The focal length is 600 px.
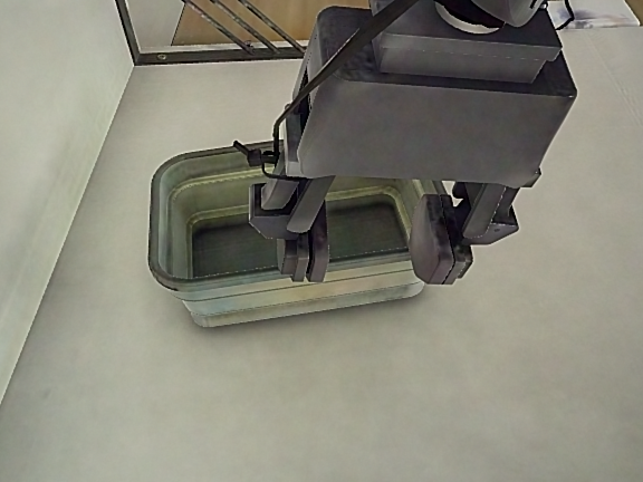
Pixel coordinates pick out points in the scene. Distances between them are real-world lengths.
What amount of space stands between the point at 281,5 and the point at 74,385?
49.5cm

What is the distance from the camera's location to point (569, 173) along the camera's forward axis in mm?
445

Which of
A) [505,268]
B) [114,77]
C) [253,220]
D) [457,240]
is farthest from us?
[114,77]

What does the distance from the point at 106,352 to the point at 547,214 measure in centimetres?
30.2

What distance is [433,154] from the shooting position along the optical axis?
0.201 m

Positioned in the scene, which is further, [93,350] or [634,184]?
[634,184]

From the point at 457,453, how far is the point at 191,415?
141 mm

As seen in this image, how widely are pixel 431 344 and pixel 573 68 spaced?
0.319 metres

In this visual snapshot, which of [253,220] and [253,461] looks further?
[253,461]

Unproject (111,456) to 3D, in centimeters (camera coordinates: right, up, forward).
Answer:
(-11.1, -11.4, 30.9)

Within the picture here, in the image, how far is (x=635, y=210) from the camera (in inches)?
16.47

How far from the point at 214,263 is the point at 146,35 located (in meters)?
0.365

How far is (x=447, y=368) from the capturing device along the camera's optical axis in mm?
340

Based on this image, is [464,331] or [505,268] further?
[505,268]

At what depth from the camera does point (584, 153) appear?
0.459 m

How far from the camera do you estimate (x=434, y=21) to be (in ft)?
0.551

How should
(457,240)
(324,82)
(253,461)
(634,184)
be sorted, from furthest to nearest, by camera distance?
(634,184)
(253,461)
(457,240)
(324,82)

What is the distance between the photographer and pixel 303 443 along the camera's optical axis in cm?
31.3

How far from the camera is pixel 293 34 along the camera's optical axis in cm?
63.0

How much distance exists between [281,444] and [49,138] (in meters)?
0.252

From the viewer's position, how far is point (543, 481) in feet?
0.978

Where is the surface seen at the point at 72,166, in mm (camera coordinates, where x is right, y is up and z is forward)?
(-182, 54, 427)

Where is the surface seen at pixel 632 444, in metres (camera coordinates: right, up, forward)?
(0.155, -0.102, 0.310)
